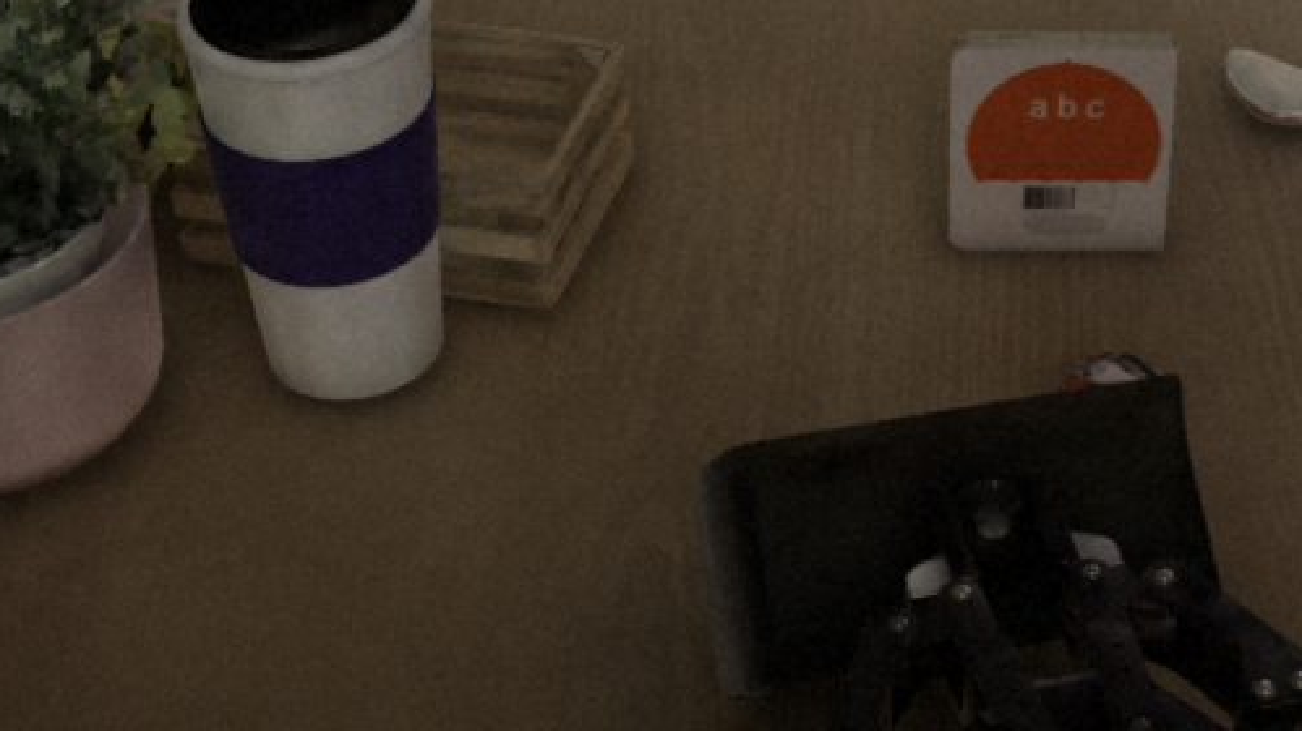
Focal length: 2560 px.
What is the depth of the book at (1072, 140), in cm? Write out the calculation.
Actual size ~ 9.0 cm
Opposite edges: (950, 140), (1170, 140)
Size in pixels = 1170 - 950 = 220 px
Distance = focal length * actual size / size in pixels = 2560 * 9.0 / 220 = 104.7 cm
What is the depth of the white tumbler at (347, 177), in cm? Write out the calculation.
Actual size ~ 7.9 cm
Opposite edges: (217, 185), (437, 172)
Size in pixels = sqrt((437 - 217)**2 + (185 - 172)**2) = 220 px
Distance = focal length * actual size / size in pixels = 2560 * 7.9 / 220 = 91.9 cm
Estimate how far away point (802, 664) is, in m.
0.705
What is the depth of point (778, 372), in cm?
100.2
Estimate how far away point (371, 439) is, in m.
0.965
